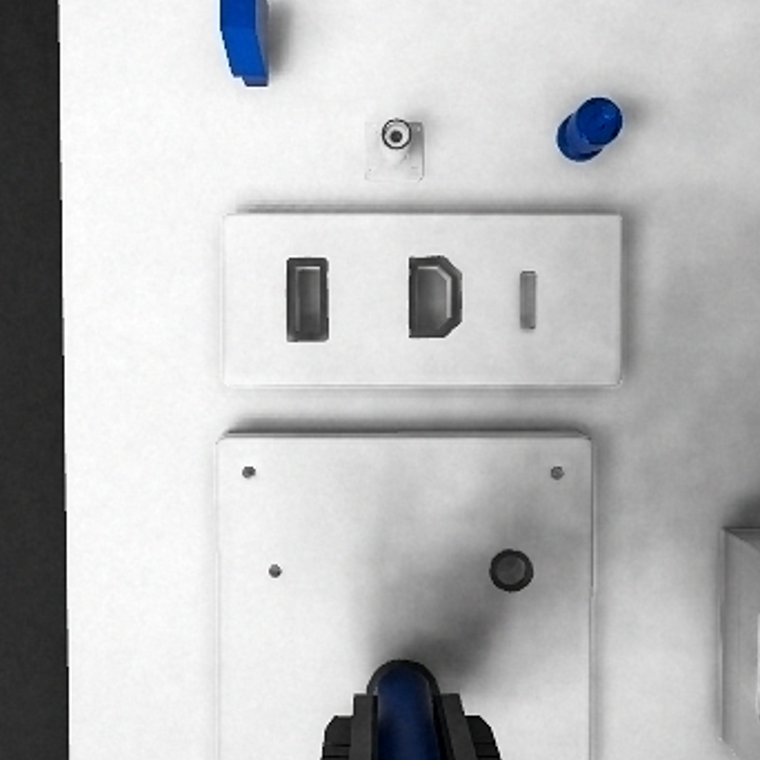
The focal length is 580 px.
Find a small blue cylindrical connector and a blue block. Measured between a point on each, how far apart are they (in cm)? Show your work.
Small blue cylindrical connector: pixel (587, 138), depth ≈ 16.1 cm
Blue block: pixel (241, 16), depth ≈ 14.9 cm
Offset across the image ≈ 9.8 cm
Depth offset = 16.1 − 14.9 = 1.2 cm
Total distance = √(offset across the image² + depth offset²) = √(9.8² + 1.2²) = 9.9 cm
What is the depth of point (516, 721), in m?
0.172
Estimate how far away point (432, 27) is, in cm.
17.5
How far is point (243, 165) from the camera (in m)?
0.176
